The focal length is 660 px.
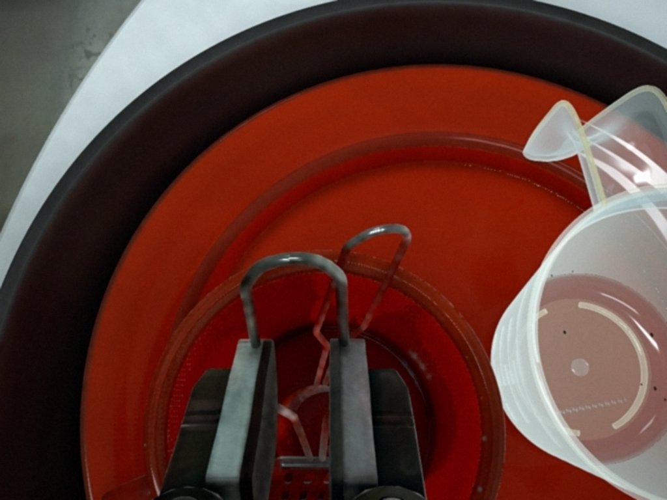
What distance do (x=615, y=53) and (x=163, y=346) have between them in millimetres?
202

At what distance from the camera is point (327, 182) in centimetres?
26.9

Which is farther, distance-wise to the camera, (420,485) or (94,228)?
(94,228)

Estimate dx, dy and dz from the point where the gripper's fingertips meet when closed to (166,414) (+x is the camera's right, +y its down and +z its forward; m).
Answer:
(-0.037, 0.017, 0.041)

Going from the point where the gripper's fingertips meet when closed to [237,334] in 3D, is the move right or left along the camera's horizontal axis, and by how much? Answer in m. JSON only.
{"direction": "left", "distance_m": 0.024}

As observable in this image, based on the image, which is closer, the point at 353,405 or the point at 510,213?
the point at 353,405

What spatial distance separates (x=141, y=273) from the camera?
0.245 m

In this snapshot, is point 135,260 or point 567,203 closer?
point 135,260

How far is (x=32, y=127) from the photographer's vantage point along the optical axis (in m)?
1.106

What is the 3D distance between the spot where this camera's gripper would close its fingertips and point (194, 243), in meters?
0.136

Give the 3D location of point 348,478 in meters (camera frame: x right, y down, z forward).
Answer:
(0.002, 0.031, 0.090)

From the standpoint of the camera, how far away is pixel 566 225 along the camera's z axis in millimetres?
264

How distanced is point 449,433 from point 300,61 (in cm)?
15.1

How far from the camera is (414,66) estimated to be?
26.3 centimetres

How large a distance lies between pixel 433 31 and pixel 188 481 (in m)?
0.212

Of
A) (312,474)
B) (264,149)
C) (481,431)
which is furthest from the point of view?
(264,149)

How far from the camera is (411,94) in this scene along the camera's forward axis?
263 millimetres

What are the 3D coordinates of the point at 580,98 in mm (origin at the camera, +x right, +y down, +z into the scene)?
(97, -59, 258)

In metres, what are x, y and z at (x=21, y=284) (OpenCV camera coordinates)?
(-0.108, 0.012, 0.227)

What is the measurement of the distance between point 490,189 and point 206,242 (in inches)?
4.58

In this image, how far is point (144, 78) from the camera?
0.310 m

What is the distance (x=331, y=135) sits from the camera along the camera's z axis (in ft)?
0.860

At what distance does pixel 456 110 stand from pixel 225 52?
0.093 meters

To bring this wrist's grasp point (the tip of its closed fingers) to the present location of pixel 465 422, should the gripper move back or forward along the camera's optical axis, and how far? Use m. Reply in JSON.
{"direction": "forward", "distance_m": 0.060}

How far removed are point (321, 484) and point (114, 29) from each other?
44.21 inches

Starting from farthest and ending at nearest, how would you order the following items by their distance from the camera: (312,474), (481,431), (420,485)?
1. (312,474)
2. (481,431)
3. (420,485)

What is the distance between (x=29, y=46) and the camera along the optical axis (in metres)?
1.143
